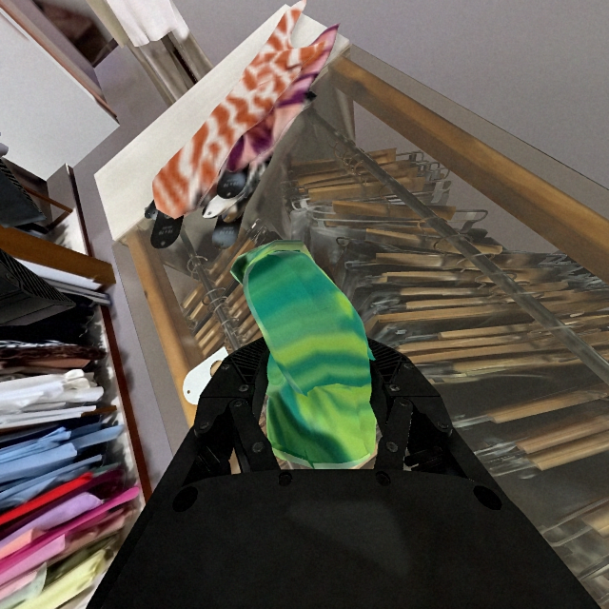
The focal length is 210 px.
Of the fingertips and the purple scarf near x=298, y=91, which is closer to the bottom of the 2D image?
The fingertips.
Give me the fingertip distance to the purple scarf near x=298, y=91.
Approximately 448 mm.
